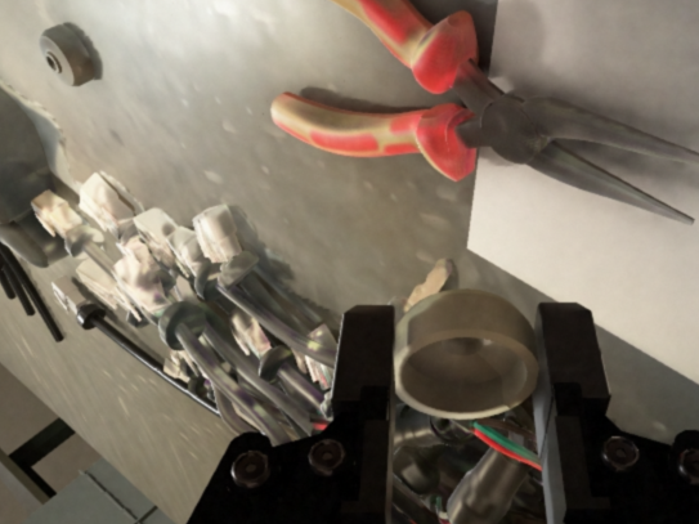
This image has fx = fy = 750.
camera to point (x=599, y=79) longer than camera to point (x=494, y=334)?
Yes.

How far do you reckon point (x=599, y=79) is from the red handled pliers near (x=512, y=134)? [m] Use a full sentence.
The straight-line distance between point (x=599, y=79) and the red handled pliers near (x=512, y=134) is 0.026 metres.

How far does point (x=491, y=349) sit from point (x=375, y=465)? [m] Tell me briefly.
The straight-line distance between point (x=375, y=465) and point (x=491, y=349) is 0.035 metres.

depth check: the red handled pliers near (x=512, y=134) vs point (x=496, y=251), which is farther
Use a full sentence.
Of the red handled pliers near (x=512, y=134) and point (x=496, y=251), the one farther from the camera is point (x=496, y=251).

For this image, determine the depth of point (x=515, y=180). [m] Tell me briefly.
The distance from the camera to point (x=515, y=180) is 0.223 metres.

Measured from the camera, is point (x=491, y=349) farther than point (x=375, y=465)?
Yes.

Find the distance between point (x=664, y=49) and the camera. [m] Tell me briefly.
Along the camera's viewing axis, point (x=664, y=49) is 0.165 metres out.

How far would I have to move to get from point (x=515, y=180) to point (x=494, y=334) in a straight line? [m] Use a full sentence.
The real-world distance between point (x=515, y=180) and point (x=494, y=334) is approximately 0.120 metres.

